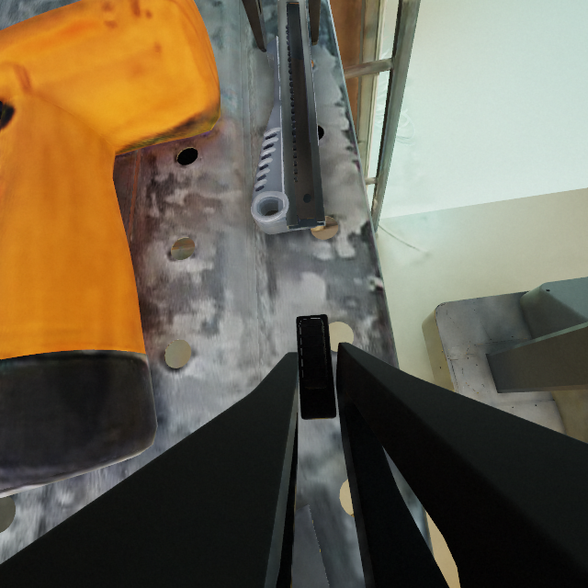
Tell me which of pixel (283, 2) and the grey utility knife handle at (270, 180) is more distant from the lens.
pixel (283, 2)

So how far away from us is the black blade slider at (323, 397) in this picture? (in inches) Roughly is fine.
approximately 3 in

Determine whether pixel (360, 491) is located at a distance greater than 3 in from the camera. Answer yes or no.
no

I'd like to know the distance between pixel (283, 2) and the black blade slider at (323, 397). (in inches) Roughly is fine.
approximately 9 in

Which of the two, pixel (243, 530) or pixel (16, 354), is further from the camera?
pixel (16, 354)

Guess how far pixel (357, 453) is from the lens. (in inches) Roughly is fine.
approximately 3 in

Determine the distance from the grey utility knife handle at (270, 180) to pixel (200, 29). (in inches) Roughly is fine.
approximately 3 in

Camera-to-pixel (200, 29) range? (in inches) Roughly is fine.
approximately 5 in

